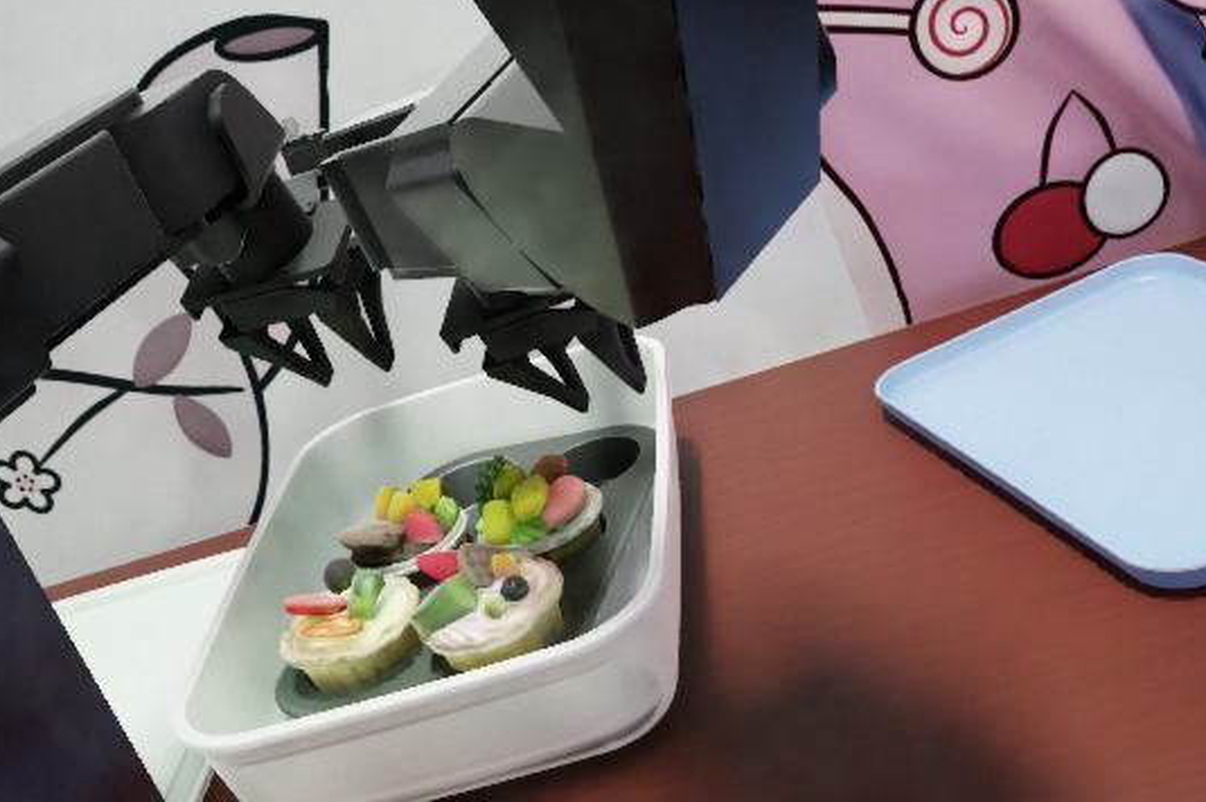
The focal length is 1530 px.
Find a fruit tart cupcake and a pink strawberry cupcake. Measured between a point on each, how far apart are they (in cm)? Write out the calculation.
Fruit tart cupcake: at (327, 631), depth ~ 77.4 cm
Pink strawberry cupcake: at (503, 607), depth ~ 74.4 cm
Offset in the image plane ~ 9.4 cm
Depth offset = 77.4 - 74.4 = 3.0 cm
Total distance = sqrt(offset in the image plane**2 + depth offset**2) = sqrt(9.4**2 + 3.0**2) = 9.9 cm
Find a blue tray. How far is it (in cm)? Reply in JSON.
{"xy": [1189, 411], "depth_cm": 81.6}
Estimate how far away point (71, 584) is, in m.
1.089
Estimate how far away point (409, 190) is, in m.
0.588
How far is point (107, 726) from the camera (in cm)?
24.1
